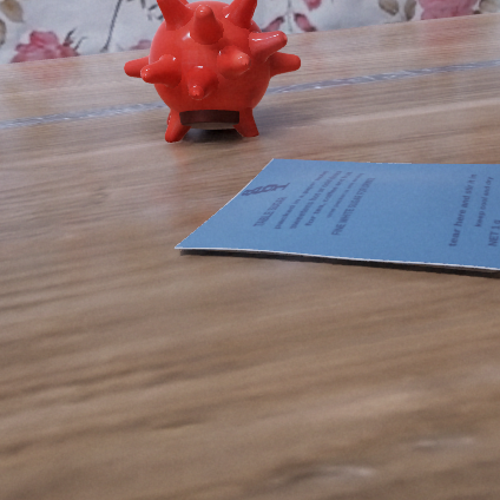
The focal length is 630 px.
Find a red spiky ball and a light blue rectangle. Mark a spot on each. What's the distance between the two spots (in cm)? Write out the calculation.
Red spiky ball: at (228, 60), depth ≈ 22.9 cm
Light blue rectangle: at (388, 224), depth ≈ 15.2 cm
Difference in the image plane ≈ 7.7 cm
Depth difference = 22.9 - 15.2 = 7.7 cm
Distance = √(difference in the image plane² + depth difference²) = √(7.7² + 7.7²) = 10.9 cm
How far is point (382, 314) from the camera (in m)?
0.12
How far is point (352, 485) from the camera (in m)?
0.08
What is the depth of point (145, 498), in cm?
8.4
